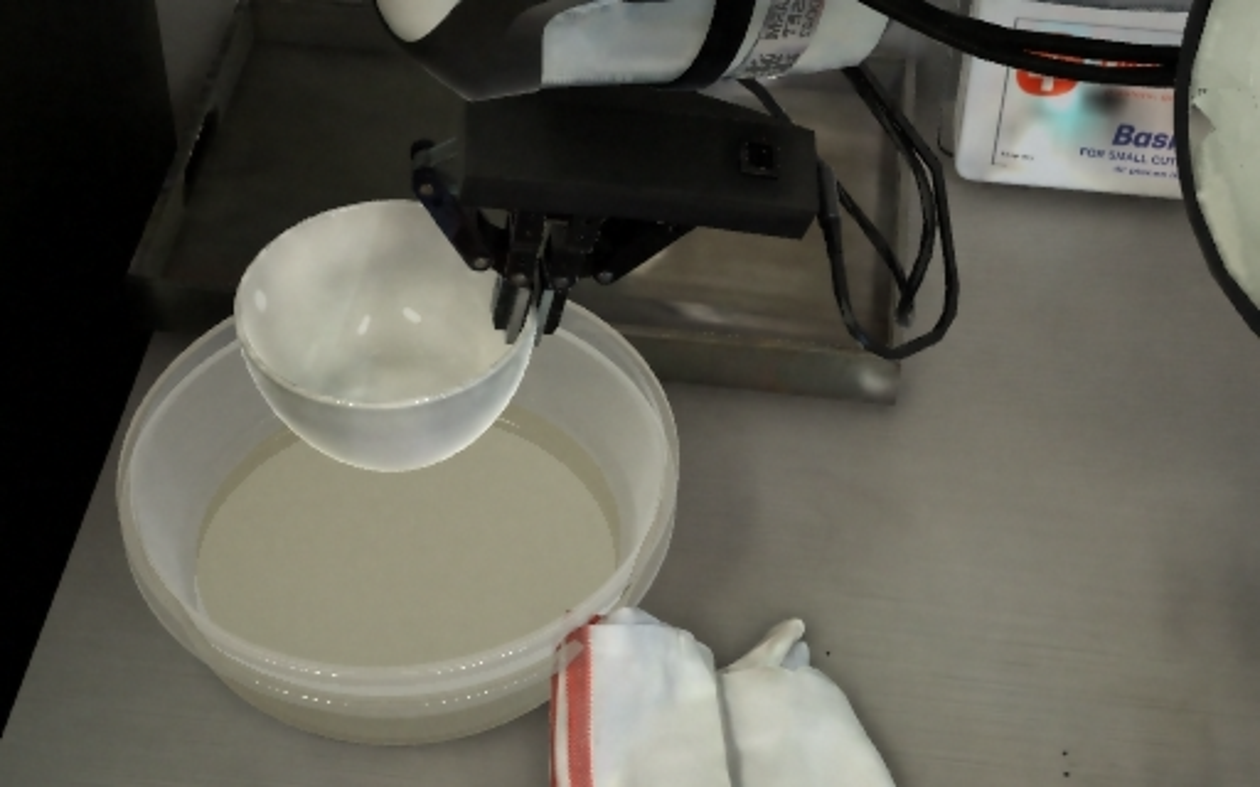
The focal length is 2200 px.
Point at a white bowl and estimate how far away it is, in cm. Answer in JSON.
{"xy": [392, 370], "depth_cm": 101.8}
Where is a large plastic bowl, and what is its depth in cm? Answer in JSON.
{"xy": [535, 680], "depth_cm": 96.4}
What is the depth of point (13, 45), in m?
1.135
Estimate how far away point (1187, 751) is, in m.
1.018
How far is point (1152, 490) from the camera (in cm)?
113.1
